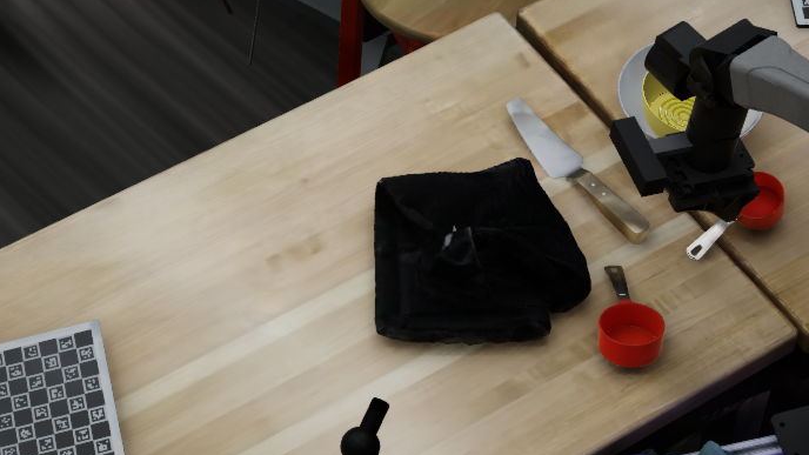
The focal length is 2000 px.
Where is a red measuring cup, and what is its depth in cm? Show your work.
Location: (634, 341)
Edge pixels: (601, 316), (660, 316)
Size in pixels = 660 − 601 = 59 px
True size ≈ 6.6 cm
Depth = focal length × true size ÷ size in pixels = 2000 × 6.6 ÷ 59 = 223.7 cm
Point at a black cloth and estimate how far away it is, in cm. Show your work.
Location: (470, 234)
Edge pixels: (375, 271), (575, 241)
Size in pixels = √((575 − 375)² + (271 − 241)²) = 202 px
True size ≈ 23.2 cm
Depth = focal length × true size ÷ size in pixels = 2000 × 23.2 ÷ 202 = 229.7 cm
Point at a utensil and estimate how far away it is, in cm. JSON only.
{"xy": [550, 151], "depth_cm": 241.6}
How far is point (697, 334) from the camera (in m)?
2.25
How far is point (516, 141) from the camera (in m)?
2.43
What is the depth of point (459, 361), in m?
2.24
